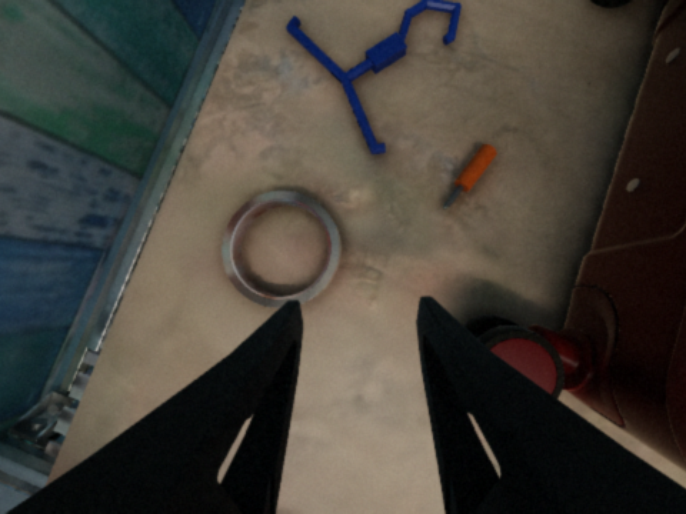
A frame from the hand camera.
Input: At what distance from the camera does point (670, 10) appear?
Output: 18.9 cm
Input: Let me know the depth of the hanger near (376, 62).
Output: 23.0 cm
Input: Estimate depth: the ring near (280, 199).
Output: 22.3 cm
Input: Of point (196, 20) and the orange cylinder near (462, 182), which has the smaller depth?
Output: the orange cylinder near (462, 182)
